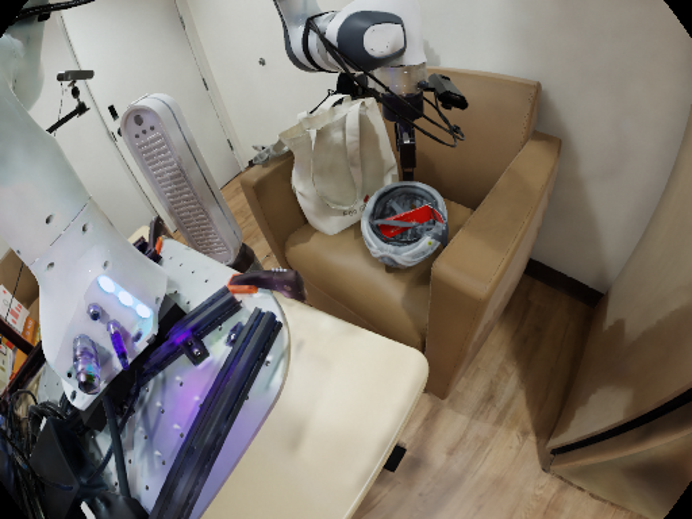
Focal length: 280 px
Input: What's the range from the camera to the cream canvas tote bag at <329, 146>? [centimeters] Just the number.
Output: 71.6
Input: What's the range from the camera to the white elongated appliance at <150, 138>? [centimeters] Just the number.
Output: 68.3
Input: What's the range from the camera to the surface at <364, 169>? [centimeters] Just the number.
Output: 74.8
